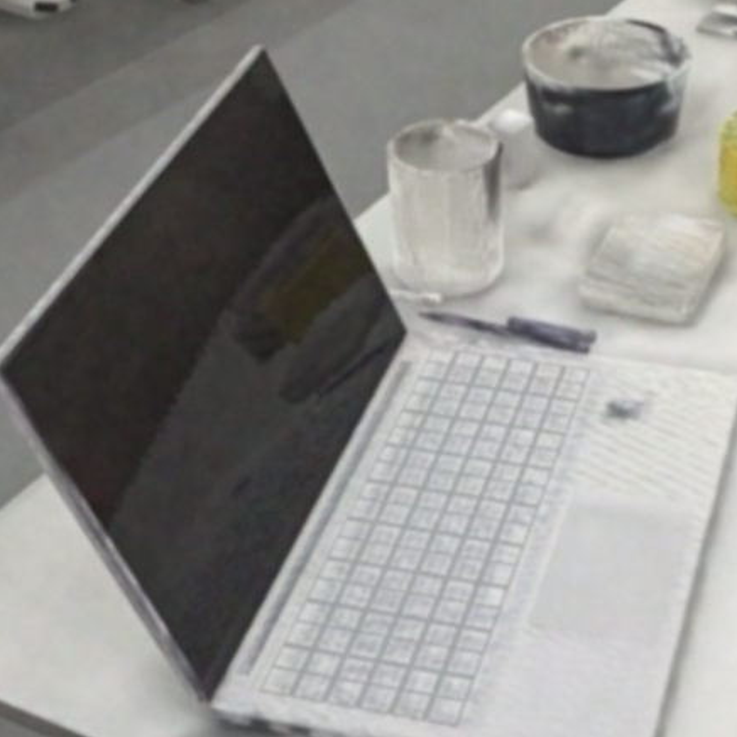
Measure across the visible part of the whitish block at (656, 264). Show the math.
Actual span: about 8.5 cm
Edges: (597, 252), (711, 275)
Span in the image = sqrt((711 - 597)^2 + (275 - 252)^2) = 116 px
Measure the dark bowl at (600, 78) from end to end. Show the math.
Actual span: about 13.0 cm
Edges: (525, 87), (686, 87)
Span in the image = 686 - 525 = 161 px
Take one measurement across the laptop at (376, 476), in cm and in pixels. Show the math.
Actual span: about 38.8 cm
Edges: (69, 265), (669, 678)
Span in the image = sqrt((669 - 69)^2 + (678 - 265)^2) = 728 px
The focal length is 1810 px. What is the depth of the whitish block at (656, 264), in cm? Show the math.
Distance from the camera = focal length * actual span / span in the image = 1810 * 8.5 / 116 = 132.6 cm
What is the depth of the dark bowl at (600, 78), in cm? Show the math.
Distance from the camera = focal length * actual span / span in the image = 1810 * 13.0 / 161 = 146.1 cm
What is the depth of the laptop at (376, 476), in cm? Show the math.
Distance from the camera = focal length * actual span / span in the image = 1810 * 38.8 / 728 = 96.5 cm
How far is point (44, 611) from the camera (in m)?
1.040
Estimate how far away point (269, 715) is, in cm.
95.6
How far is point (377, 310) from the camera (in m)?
1.217
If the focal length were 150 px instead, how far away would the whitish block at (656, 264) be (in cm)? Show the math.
Distance from the camera = focal length * actual span / span in the image = 150 * 8.5 / 116 = 11.0 cm
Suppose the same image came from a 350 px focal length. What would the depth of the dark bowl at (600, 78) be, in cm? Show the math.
Distance from the camera = focal length * actual span / span in the image = 350 * 13.0 / 161 = 28.3 cm
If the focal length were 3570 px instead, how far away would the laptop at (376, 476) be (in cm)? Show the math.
Distance from the camera = focal length * actual span / span in the image = 3570 * 38.8 / 728 = 190.3 cm
